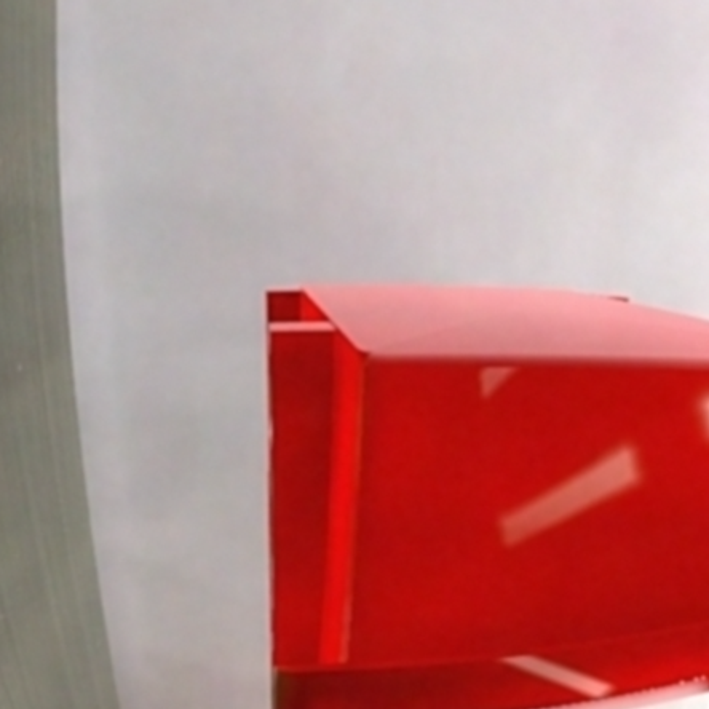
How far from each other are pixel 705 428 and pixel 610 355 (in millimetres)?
19

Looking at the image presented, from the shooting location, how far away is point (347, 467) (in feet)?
0.287

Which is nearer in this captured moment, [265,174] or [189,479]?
[265,174]

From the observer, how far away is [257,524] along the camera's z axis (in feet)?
1.521

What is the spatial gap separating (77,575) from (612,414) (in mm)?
416

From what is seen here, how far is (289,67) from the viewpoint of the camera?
15.09 inches

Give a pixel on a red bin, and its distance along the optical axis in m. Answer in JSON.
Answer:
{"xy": [534, 505], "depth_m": 0.079}

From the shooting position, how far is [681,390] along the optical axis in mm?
84

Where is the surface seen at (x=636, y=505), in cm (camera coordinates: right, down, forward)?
(3.9, 1.9, 8.1)

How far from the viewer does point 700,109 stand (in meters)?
0.382

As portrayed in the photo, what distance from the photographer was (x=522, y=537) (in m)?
0.078

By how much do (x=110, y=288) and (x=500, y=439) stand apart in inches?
15.47

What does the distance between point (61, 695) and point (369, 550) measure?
1.325 ft

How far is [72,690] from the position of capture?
378mm

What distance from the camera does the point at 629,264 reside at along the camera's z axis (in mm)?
410

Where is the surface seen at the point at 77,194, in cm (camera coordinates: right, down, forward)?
(-18.6, -11.5, 40.4)

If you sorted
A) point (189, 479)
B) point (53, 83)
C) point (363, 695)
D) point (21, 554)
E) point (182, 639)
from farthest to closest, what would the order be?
point (182, 639) → point (189, 479) → point (53, 83) → point (21, 554) → point (363, 695)

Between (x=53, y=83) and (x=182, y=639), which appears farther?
(x=182, y=639)
